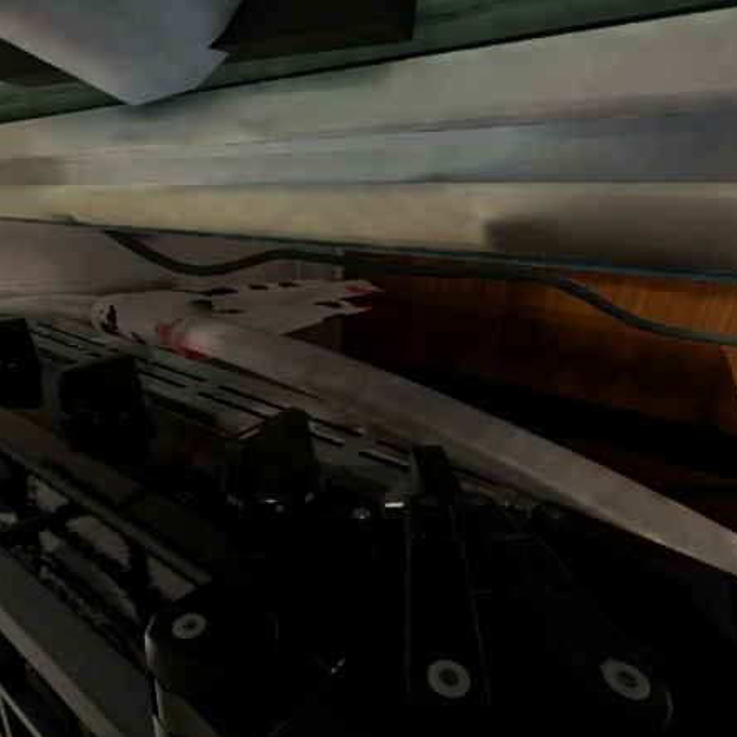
### What's the distance between the stove knob near 109,384 and the hanging towel near 235,304? Round it. Tell me briefly.
Around 12 centimetres, point to point.

### Distance, pixel 107,65 to pixel 65,501? Round it. Tell me briefly.
approx 19 centimetres

### the hanging towel near 235,304 vs the stove knob near 109,384, which is further away
Tell me briefly.
The hanging towel, I'd say.

